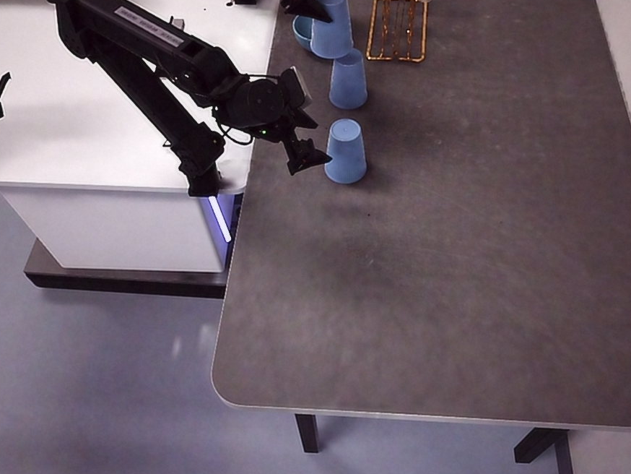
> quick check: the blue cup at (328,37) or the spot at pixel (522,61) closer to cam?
the blue cup at (328,37)
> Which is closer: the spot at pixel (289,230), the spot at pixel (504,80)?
the spot at pixel (289,230)
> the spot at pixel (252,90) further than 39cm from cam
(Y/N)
Y
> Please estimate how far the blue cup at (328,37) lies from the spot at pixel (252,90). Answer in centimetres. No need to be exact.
35cm
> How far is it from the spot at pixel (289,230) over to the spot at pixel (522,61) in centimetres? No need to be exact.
68cm
